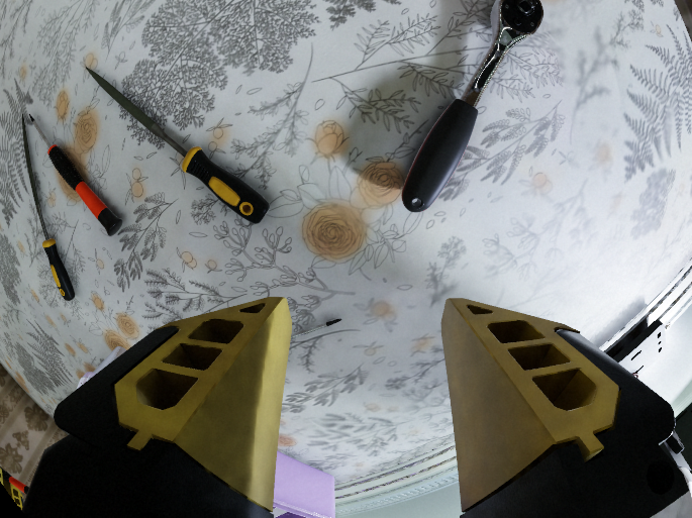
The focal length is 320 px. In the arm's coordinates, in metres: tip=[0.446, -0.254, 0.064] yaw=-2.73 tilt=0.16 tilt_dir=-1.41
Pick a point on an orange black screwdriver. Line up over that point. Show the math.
Orange black screwdriver: pixel (81, 186)
Going straight down, the gripper lands at: (363, 208)
Gap right in the picture ≈ -0.208 m
Gap up in the picture ≈ 0.025 m
Picture right, in the arm's axes = (cos(yaw), sin(yaw)) = (cos(-2.73), sin(-2.73)) = (-0.916, -0.400)
Picture up, in the arm's axes = (-sin(yaw), cos(yaw)) = (0.400, -0.916)
Move = gap right · picture right + gap up · picture up = -0.208 · (-0.916, -0.400) + 0.025 · (0.400, -0.916) = (0.201, 0.060) m
New position = tip + move = (0.446, -0.254) + (0.201, 0.060) = (0.647, -0.194) m
Length of the move = √(0.201² + 0.060²) = 0.210 m
Already lined up (within 0.02 m)? 0.210 ≥ 0.02, so no
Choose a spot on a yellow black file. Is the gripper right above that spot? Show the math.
Yellow black file: pixel (238, 199)
Going straight down, the gripper lands at: (363, 208)
Gap right in the picture ≈ -0.070 m
Gap up in the picture ≈ 0.011 m
Picture right, in the arm's axes = (cos(yaw), sin(yaw)) = (cos(-2.73), sin(-2.73)) = (-0.916, -0.400)
Picture up, in the arm's axes = (-sin(yaw), cos(yaw)) = (0.400, -0.916)
Move = gap right · picture right + gap up · picture up = -0.070 · (-0.916, -0.400) + 0.011 · (0.400, -0.916) = (0.069, 0.018) m
New position = tip + move = (0.446, -0.254) + (0.069, 0.018) = (0.515, -0.236) m
Length of the move = √(0.069² + 0.018²) = 0.071 m
Lined up (within 0.02 m)? 0.071 ≥ 0.02, so no
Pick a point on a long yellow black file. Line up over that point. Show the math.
Long yellow black file: pixel (59, 272)
Going straight down, the gripper lands at: (363, 208)
Gap right in the picture ≈ -0.280 m
Gap up in the picture ≈ -0.048 m
Picture right, in the arm's axes = (cos(yaw), sin(yaw)) = (cos(-2.73), sin(-2.73)) = (-0.916, -0.400)
Picture up, in the arm's axes = (-sin(yaw), cos(yaw)) = (0.400, -0.916)
Move = gap right · picture right + gap up · picture up = -0.280 · (-0.916, -0.400) + (-0.048) · (0.400, -0.916) = (0.237, 0.156) m
New position = tip + move = (0.446, -0.254) + (0.237, 0.156) = (0.683, -0.098) m
Length of the move = √(0.237² + 0.156²) = 0.284 m
Already lined up (within 0.02 m)? 0.284 ≥ 0.02, so no
